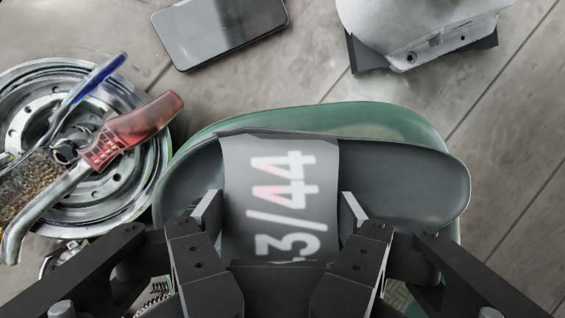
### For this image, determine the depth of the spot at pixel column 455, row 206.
approximately 0.204 meters

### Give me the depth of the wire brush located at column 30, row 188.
approximately 0.256 meters

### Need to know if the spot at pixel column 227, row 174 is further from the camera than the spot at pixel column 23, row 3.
no

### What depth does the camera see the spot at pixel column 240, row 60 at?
approximately 0.329 meters

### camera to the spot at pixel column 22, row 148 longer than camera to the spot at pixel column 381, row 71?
no

